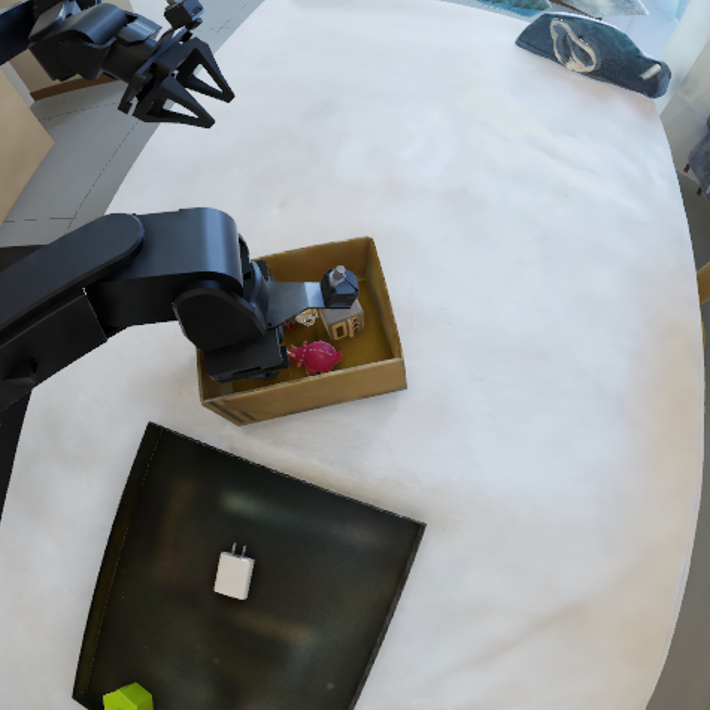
sensor-to-white power adapter located at (237,575) distance (mm):
376
sensor-to-black tray located at (270,654) distance (mm):
357
sensor-to-spot at pixel (202,296) distance (mm):
250
sensor-to-spot at pixel (390,367) distance (mm):
375
sensor-to-spot at pixel (313,276) distance (mm):
463
sensor-to-spot at pixel (194,217) distance (mm):
259
the spot at pixel (208,709) z distance from camera (mm):
330
the spot at pixel (321,330) camera distance (mm):
464
